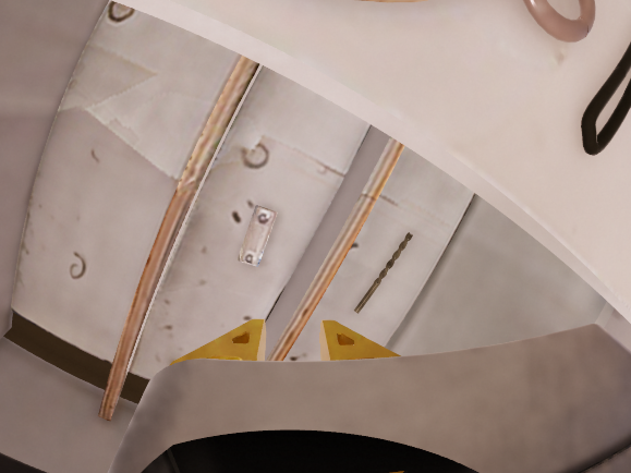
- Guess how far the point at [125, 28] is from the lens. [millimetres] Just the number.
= 191
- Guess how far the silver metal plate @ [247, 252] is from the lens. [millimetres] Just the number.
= 255
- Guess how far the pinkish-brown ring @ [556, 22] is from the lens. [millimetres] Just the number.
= 49
